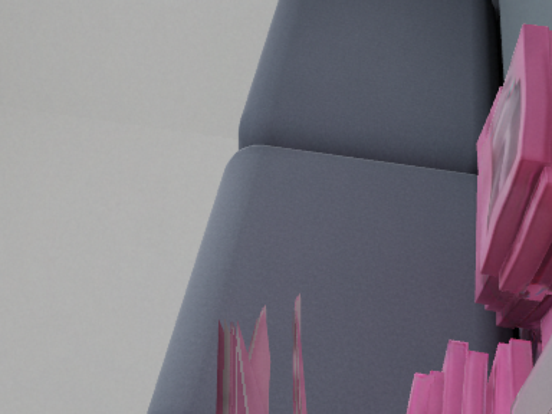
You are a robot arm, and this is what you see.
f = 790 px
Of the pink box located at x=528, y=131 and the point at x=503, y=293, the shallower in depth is the pink box located at x=528, y=131.
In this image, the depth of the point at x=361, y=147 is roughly 135.7 cm.
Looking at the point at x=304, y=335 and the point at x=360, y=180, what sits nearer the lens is the point at x=304, y=335.
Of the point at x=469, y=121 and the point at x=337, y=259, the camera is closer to the point at x=337, y=259.
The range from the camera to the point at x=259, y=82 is 145.4 cm.
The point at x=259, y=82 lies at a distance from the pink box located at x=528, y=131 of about 89.6 cm.
